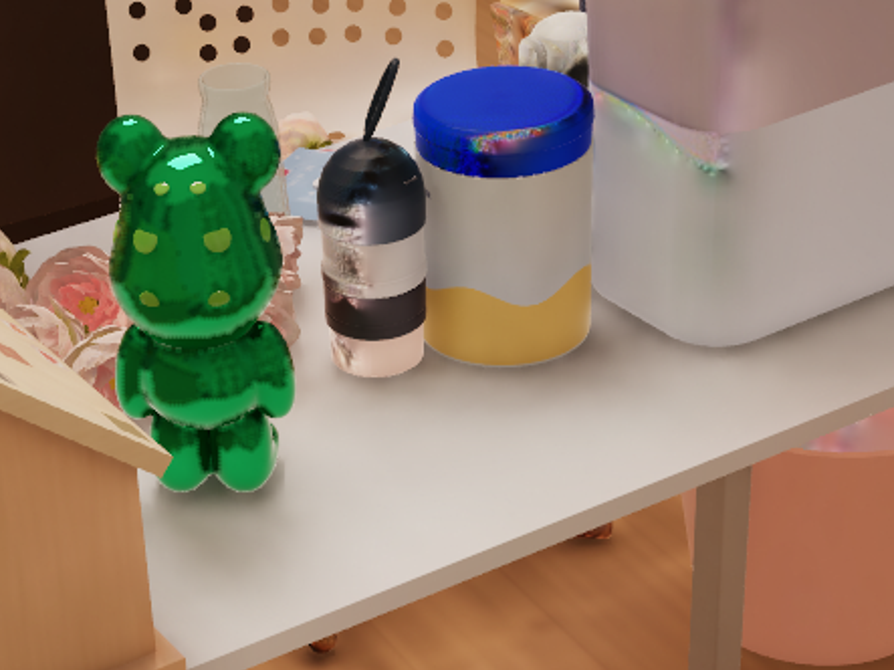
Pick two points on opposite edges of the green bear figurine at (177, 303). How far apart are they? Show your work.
Actual size ≈ 9.6 cm
Edge pixels: (121, 308), (272, 297)
Apparent size = √((272 - 121)² + (308 - 297)²) = 151 px
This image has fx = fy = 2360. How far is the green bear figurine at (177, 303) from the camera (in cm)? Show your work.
Distance = focal length · actual size / apparent size = 2360 · 9.6 / 151 = 150.0 cm
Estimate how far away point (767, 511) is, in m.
2.420
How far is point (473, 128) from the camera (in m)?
1.645
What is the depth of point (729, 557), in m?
2.421
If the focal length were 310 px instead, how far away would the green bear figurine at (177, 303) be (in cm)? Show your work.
Distance = focal length · actual size / apparent size = 310 · 9.6 / 151 = 19.7 cm
